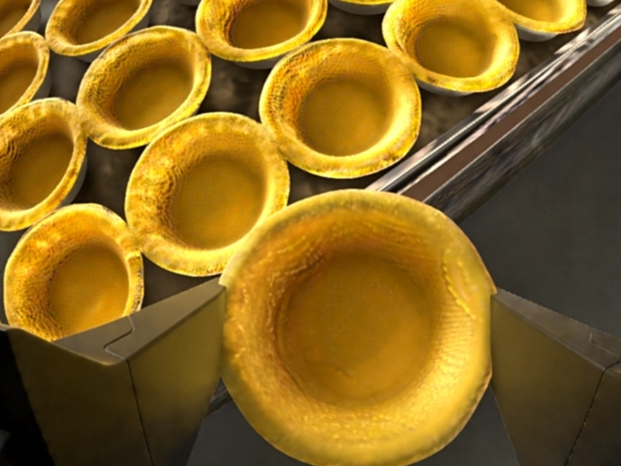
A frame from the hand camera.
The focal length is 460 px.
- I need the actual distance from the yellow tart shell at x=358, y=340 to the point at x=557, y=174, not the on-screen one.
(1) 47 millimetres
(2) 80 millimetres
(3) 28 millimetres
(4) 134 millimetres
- (4) 134 millimetres
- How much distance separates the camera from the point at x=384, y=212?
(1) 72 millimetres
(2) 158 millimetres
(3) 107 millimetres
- (3) 107 millimetres
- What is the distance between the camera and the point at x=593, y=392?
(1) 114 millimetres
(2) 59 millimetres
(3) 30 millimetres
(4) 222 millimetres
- (2) 59 millimetres
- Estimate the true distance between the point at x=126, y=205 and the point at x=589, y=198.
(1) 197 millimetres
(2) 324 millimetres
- (1) 197 millimetres
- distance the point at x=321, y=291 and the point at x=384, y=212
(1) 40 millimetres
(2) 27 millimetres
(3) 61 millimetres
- (2) 27 millimetres
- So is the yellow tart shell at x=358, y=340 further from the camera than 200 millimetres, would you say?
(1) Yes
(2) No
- (2) No
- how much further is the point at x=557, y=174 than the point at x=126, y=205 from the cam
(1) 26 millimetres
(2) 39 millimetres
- (1) 26 millimetres
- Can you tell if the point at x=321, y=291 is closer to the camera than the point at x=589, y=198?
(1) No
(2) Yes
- (2) Yes
